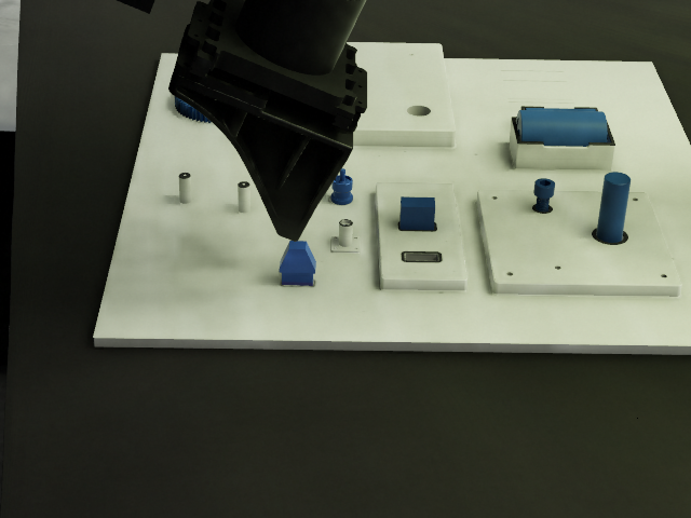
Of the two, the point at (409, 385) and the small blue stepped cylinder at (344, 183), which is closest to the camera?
Should be the point at (409, 385).
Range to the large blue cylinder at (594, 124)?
It's 95.8 cm away.
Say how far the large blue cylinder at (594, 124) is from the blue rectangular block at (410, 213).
It's about 16.6 cm.
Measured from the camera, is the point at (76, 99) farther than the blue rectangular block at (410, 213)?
yes
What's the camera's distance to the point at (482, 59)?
The depth is 111.7 cm.
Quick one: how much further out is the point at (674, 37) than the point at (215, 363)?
By about 39.9 cm.
